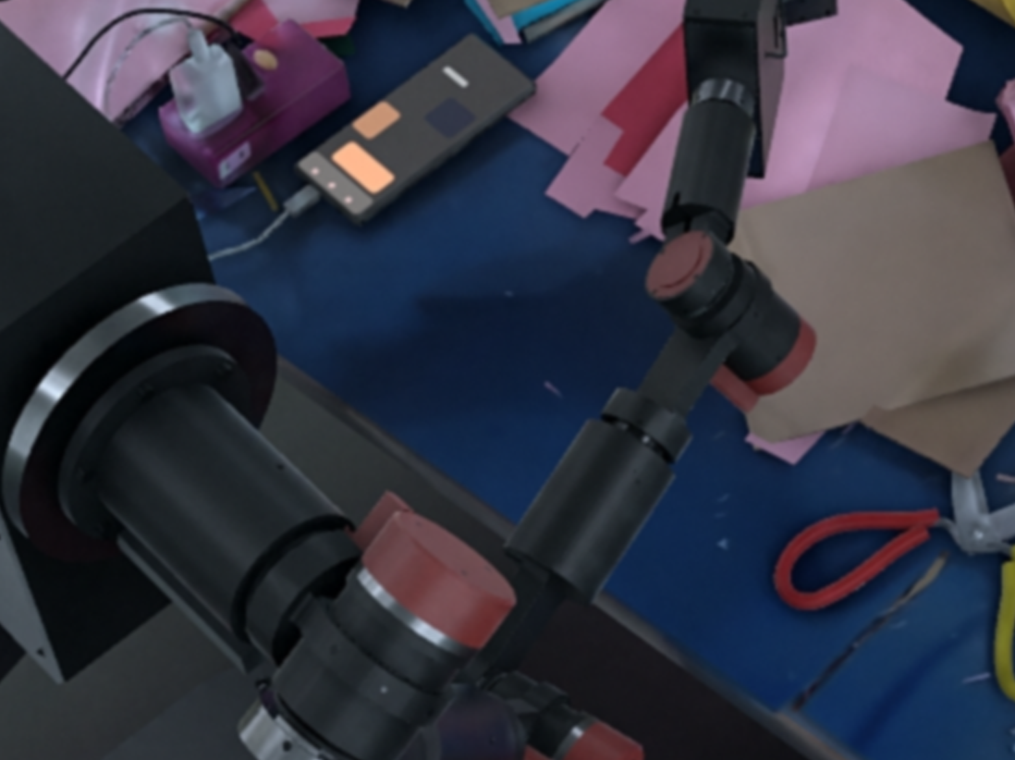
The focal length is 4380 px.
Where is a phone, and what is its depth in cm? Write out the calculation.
Pixel: (343, 162)
Opposite edges: (323, 197), (507, 60)
Size in pixels = √((507 − 323)² + (197 − 60)²) = 229 px
Actual size ≈ 16.1 cm
Distance from the camera = focal length × actual size ÷ size in pixels = 4380 × 16.1 ÷ 229 = 307.9 cm
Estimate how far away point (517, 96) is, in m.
2.936
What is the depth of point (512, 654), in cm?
248.3
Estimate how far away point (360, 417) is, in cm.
281.4
